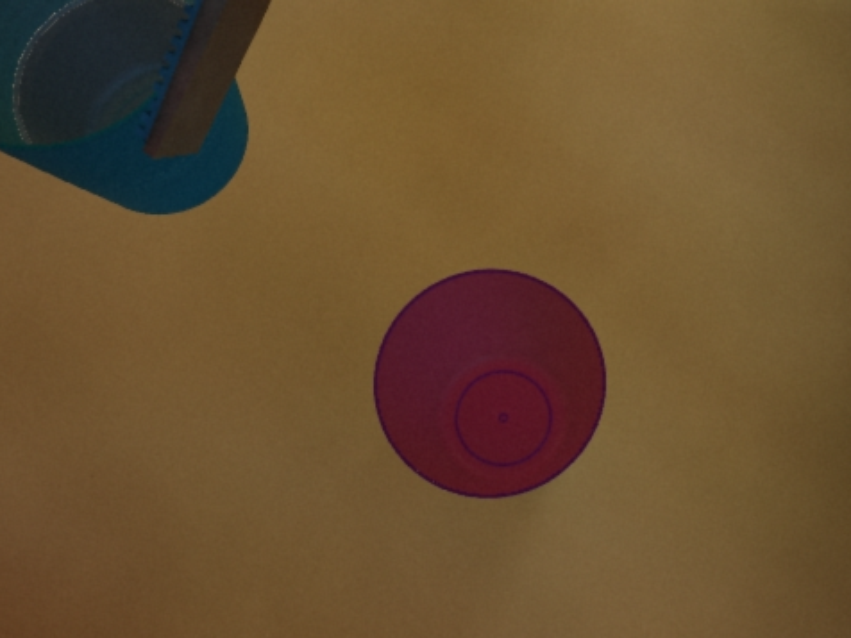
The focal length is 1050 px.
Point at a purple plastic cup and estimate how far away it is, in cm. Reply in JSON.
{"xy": [496, 370], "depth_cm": 42.2}
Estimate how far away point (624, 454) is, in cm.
41.5
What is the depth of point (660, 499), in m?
0.412
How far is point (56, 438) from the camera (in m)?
0.421
